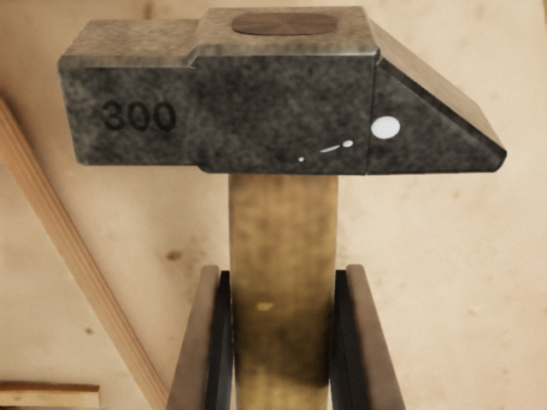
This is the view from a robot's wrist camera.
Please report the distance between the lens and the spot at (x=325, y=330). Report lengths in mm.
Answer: 139 mm
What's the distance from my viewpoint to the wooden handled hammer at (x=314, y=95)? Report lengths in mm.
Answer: 102 mm
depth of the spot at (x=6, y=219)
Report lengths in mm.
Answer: 196 mm
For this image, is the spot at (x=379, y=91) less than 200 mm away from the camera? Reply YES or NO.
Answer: YES
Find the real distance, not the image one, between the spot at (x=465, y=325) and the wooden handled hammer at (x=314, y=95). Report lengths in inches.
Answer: 6.6 in
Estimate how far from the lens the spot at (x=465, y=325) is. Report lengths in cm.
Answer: 24.2 cm
